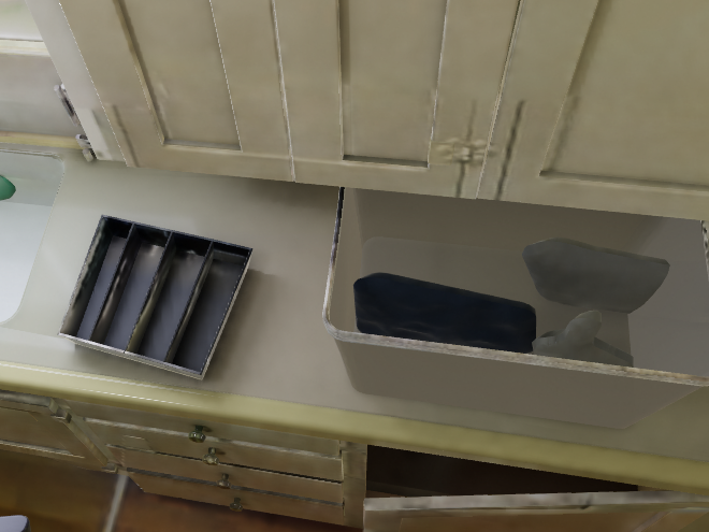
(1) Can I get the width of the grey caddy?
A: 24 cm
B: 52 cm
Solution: A
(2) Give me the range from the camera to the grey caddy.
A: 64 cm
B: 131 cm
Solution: B
